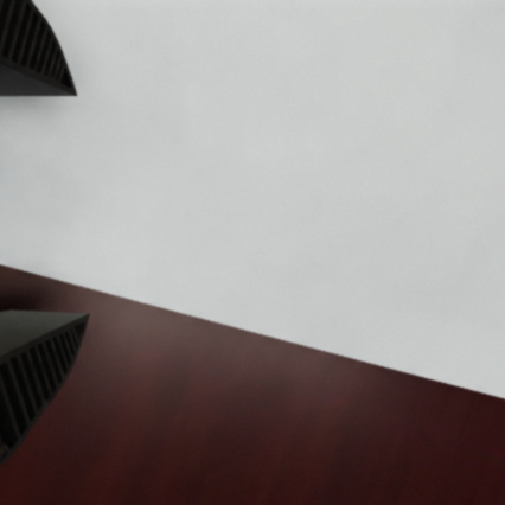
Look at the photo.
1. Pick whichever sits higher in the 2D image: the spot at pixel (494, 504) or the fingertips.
the fingertips
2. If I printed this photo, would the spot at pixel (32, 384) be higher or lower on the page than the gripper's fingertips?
lower
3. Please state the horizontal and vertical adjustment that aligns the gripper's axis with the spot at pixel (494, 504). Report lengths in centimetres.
right by 14.4 / down by 14.2
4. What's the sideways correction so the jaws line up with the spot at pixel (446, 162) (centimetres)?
right by 11.6
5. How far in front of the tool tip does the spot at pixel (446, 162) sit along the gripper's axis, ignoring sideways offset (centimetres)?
9.1
